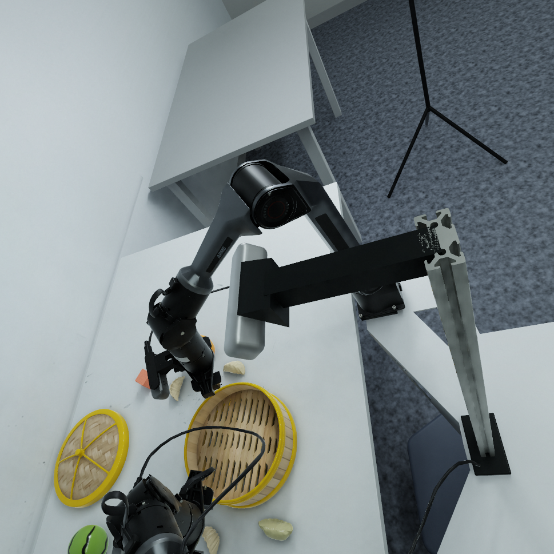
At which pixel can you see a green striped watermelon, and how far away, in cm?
[88,540], 75.8 cm

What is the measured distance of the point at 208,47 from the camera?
207.3cm

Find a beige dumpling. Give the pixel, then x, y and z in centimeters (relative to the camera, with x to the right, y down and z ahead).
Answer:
(213, 539), at (-11.4, 47.1, 70.0)

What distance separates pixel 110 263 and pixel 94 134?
492mm

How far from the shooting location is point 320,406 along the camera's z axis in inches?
30.04

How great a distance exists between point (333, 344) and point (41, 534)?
0.802 metres

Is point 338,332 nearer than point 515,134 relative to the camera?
Yes

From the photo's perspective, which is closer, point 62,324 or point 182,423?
point 182,423

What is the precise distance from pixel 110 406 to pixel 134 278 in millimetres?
418

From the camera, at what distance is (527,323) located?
1381 mm

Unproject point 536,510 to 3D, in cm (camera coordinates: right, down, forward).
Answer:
(36.7, 33.0, 55.9)

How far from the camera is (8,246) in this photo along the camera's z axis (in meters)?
1.017

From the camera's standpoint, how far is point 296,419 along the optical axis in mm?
770

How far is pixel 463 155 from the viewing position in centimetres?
189.9

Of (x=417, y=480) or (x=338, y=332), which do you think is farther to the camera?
(x=417, y=480)

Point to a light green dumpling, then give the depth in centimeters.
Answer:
(282, 528), 66.1 centimeters

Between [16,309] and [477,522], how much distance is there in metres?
1.084

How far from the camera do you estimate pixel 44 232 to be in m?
1.124

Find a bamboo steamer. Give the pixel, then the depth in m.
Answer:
[279,465], 0.691 m

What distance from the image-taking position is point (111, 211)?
55.13 inches

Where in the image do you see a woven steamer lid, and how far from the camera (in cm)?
[92,469], 88.8 cm

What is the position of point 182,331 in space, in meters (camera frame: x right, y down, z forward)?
(-0.144, 0.084, 0.595)
